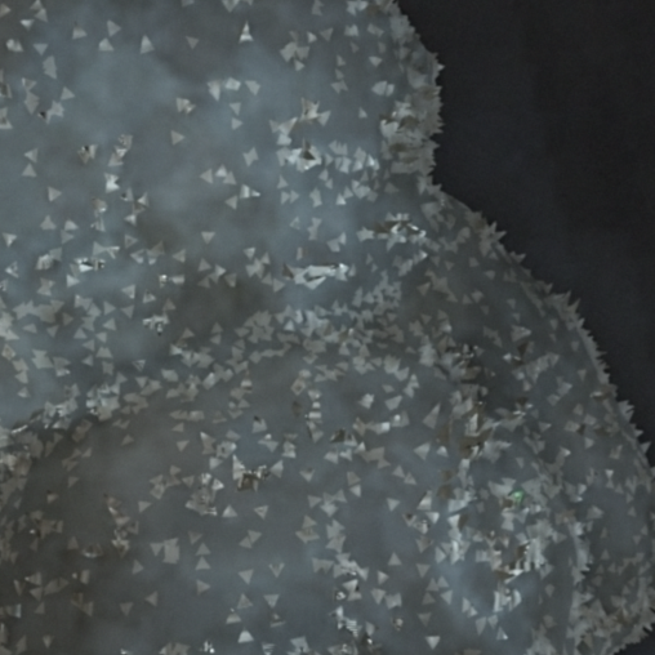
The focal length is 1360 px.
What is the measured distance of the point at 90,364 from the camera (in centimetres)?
12.8

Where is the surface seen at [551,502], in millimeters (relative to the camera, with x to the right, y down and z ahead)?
(22, 18, 135)

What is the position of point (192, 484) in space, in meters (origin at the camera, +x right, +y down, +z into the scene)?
(-0.012, 0.014, 0.119)

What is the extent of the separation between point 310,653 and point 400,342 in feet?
0.127

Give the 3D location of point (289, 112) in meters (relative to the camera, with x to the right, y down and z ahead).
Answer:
(-0.004, -0.020, 0.131)

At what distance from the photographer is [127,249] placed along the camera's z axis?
125 millimetres

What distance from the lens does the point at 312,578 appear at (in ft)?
0.372

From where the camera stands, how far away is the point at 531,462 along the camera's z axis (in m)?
0.138

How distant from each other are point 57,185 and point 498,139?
0.101 m

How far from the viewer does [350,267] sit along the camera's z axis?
0.135 metres

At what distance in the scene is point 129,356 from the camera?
129 mm

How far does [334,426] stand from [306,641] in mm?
20

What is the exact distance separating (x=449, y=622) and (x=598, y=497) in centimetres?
3.8

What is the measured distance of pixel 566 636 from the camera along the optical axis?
0.446ft

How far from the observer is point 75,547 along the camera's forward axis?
4.69 inches

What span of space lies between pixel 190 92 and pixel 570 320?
0.192 ft

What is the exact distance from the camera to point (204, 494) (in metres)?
0.117
